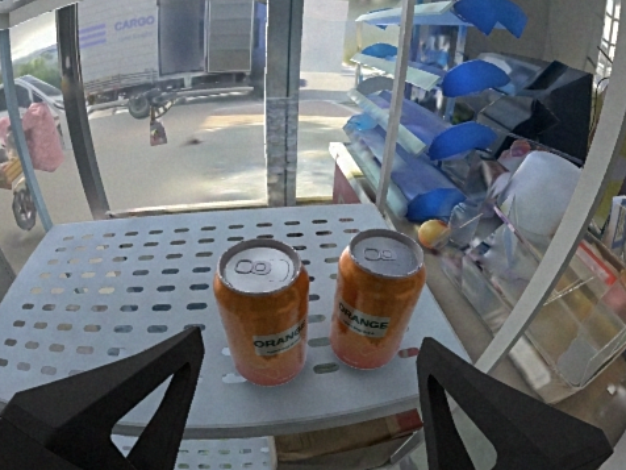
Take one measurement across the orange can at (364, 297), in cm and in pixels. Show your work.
Real span ≈ 6.0 cm
Endpoints: (334, 294), (416, 304)
Span in the image = √((416 − 334)² + (304 − 294)²) = 83 px
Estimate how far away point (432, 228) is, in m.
0.424
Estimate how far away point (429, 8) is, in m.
0.347
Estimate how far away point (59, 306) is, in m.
0.259
